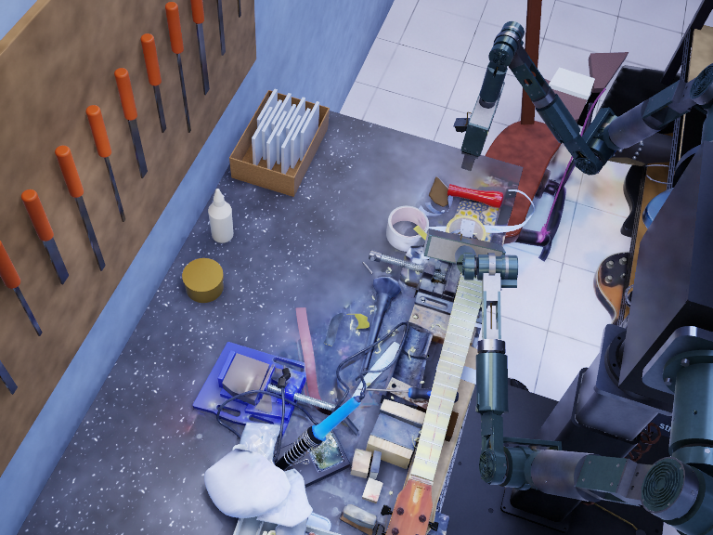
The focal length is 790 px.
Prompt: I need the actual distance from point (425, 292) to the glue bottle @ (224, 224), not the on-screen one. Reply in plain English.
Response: The segment joining point (425, 292) and the glue bottle @ (224, 224) has a length of 0.46 meters.

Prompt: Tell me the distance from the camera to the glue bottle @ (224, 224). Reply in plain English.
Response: The distance between the lens and the glue bottle @ (224, 224) is 1.69 meters.

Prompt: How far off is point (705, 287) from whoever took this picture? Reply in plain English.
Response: The scene depth at point (705, 287) is 1.06 meters.

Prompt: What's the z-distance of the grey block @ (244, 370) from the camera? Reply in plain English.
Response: From the look of it, the grey block @ (244, 370) is 1.52 meters from the camera.

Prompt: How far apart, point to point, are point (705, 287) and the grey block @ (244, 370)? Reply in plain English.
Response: The 3D distance between point (705, 287) and the grey block @ (244, 370) comes to 0.85 meters.

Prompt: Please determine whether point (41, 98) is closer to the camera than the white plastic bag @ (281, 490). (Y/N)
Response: Y

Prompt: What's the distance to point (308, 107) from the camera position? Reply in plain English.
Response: The distance from the camera to point (308, 107) is 1.93 meters.

